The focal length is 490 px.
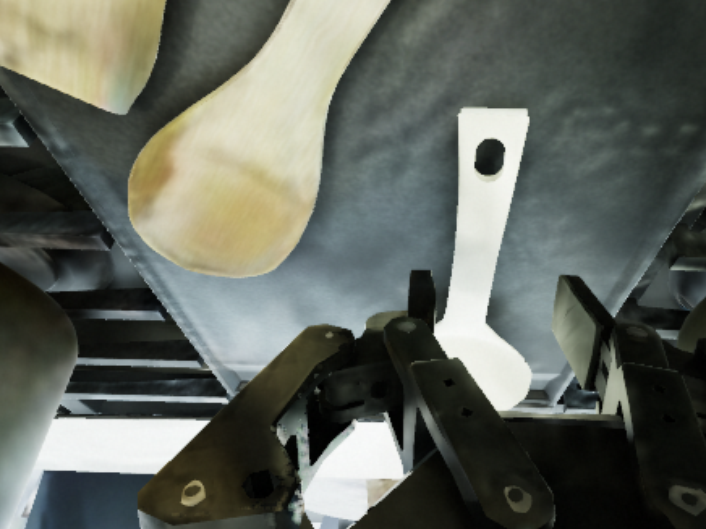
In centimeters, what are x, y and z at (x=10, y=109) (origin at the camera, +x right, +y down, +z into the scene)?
(-11.1, -5.3, 18.0)

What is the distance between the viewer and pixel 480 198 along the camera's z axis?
6.37 inches

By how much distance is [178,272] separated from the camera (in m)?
0.245

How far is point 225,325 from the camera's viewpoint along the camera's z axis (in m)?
0.285

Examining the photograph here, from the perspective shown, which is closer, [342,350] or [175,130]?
[342,350]

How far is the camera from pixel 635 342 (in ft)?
0.366

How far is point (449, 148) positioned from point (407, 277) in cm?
8.0

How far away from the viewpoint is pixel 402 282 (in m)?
0.232

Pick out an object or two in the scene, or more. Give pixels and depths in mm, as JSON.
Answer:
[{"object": "wooden spoon", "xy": [245, 135], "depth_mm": 161}, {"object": "utensil", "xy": [457, 338], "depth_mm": 267}]

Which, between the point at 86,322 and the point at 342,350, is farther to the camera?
the point at 86,322

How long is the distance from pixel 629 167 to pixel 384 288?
4.82 inches

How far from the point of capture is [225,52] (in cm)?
14.6

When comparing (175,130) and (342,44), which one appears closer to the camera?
(342,44)

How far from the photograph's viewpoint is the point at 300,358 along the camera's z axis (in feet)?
0.363

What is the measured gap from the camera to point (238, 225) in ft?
0.656

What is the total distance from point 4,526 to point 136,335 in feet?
0.553

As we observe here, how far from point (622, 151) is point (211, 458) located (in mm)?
152

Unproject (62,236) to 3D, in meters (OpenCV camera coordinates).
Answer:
(-0.118, -0.013, 0.224)
